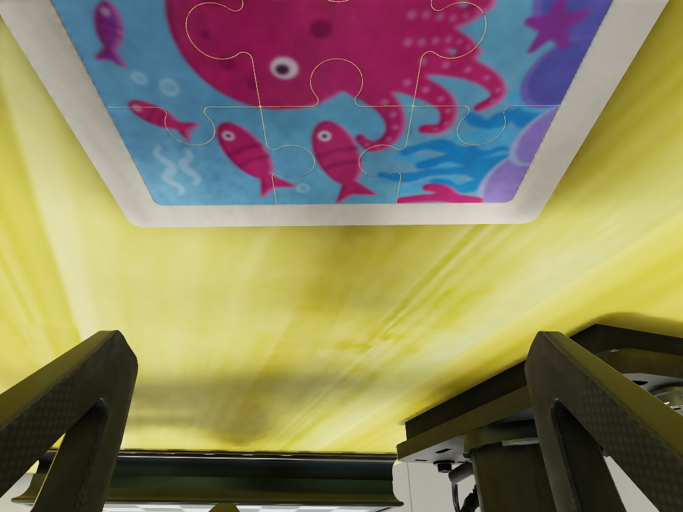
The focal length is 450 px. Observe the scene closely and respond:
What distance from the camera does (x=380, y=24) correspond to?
77 mm

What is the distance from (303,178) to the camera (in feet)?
0.35

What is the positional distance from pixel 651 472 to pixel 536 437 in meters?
0.18

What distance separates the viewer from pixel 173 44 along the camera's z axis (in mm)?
79

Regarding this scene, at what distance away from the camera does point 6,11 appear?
74 millimetres

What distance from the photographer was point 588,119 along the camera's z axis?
95mm

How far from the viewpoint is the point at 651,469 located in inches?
2.54

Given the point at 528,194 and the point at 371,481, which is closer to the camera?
the point at 528,194

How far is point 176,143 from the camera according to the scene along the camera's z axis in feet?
0.32

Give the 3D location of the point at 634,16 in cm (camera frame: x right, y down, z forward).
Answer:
(5.0, -4.1, 7.7)

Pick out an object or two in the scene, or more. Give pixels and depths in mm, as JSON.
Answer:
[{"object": "puzzle tray", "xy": [53, 47], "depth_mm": 79}]

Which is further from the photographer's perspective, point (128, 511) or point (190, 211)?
point (128, 511)

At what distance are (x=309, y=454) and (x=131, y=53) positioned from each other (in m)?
0.40

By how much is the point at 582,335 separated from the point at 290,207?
5.98 inches

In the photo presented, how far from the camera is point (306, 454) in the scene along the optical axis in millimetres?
415

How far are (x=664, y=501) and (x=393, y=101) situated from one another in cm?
7.9

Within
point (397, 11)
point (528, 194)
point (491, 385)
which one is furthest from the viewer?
point (491, 385)

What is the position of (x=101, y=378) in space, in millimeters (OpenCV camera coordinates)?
(-49, 25, 90)
